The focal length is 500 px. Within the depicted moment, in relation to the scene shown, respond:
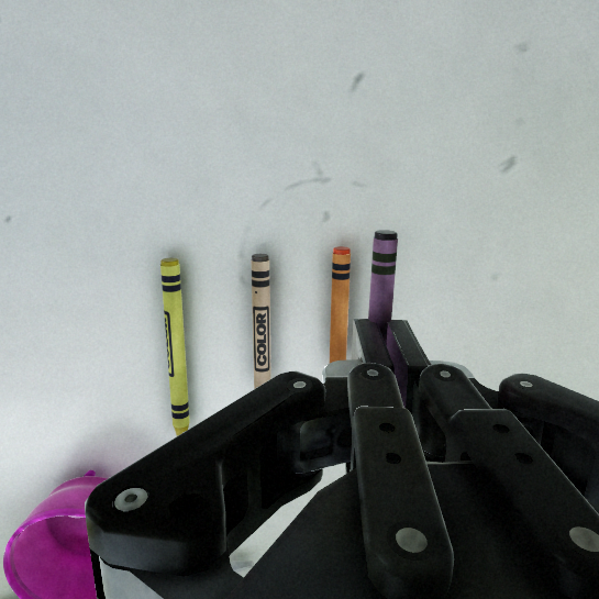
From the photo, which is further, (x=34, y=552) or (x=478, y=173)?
(x=34, y=552)

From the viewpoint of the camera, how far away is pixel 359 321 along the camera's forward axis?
0.543ft

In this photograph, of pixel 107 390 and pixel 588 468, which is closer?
pixel 588 468

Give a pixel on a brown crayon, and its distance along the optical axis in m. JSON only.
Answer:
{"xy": [263, 337], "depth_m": 0.219}

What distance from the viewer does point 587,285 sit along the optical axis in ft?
0.744

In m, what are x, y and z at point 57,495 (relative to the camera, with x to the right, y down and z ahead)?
(-0.106, 0.086, 0.225)

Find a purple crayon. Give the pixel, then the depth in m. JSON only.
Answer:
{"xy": [380, 308], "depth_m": 0.162}

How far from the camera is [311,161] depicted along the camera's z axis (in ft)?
0.667

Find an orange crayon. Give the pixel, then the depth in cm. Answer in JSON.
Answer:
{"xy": [339, 263], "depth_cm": 21.0}

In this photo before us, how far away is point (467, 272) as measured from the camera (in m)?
0.222

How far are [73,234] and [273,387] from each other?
0.134 m

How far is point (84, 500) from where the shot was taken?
0.221 metres

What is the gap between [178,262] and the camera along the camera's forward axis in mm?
210

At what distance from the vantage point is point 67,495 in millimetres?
224

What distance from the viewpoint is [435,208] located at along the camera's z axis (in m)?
0.212

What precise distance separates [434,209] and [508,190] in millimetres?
33

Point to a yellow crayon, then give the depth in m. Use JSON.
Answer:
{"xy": [175, 362], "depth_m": 0.221}

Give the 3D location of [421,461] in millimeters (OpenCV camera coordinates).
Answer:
(21, 28, 88)

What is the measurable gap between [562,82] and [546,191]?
44 mm

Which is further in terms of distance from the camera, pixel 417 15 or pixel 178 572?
pixel 417 15
